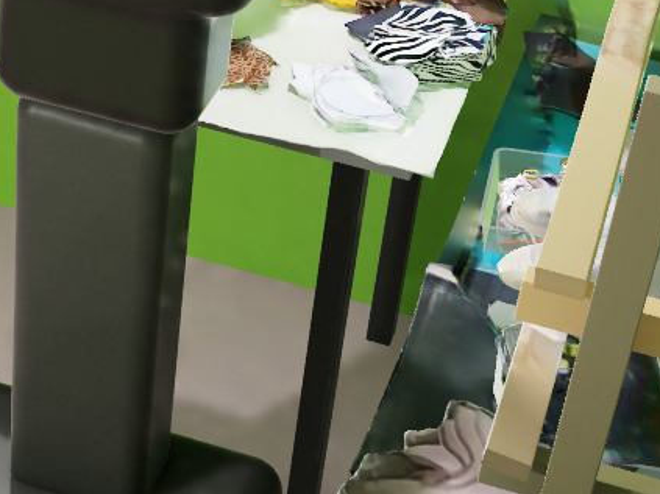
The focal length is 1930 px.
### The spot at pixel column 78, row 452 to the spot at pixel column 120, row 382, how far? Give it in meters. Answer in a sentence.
The straight-line distance between the spot at pixel column 78, row 452 and the spot at pixel column 120, row 382 is 0.14 m.

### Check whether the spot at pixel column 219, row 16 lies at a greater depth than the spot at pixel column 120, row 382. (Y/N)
N

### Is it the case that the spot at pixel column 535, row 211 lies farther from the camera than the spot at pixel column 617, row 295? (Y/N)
Y

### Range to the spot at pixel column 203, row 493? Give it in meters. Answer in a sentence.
From the lens, the spot at pixel column 203, row 493 is about 2.43 m away.

